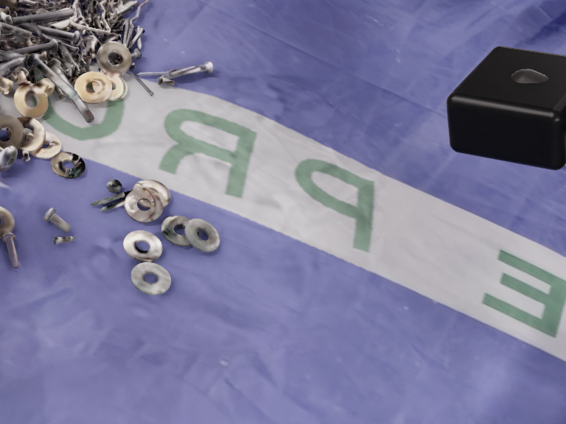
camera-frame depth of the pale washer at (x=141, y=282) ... 65.6 cm.
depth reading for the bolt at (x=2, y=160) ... 67.0 cm.
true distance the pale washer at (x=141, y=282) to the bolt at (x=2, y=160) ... 7.9 cm.
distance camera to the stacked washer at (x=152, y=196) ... 68.5 cm.
